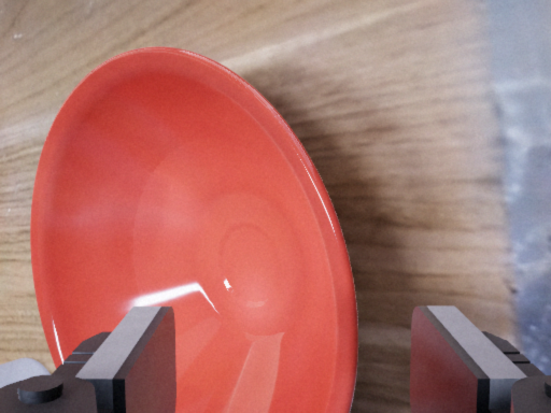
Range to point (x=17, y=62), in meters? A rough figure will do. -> Approximately 0.37 m
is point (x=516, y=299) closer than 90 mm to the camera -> No
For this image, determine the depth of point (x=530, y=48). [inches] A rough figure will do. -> Approximately 7 in
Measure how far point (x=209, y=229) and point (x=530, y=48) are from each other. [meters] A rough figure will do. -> Approximately 0.14 m
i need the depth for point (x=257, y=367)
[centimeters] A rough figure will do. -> Approximately 26 cm
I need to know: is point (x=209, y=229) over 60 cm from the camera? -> No
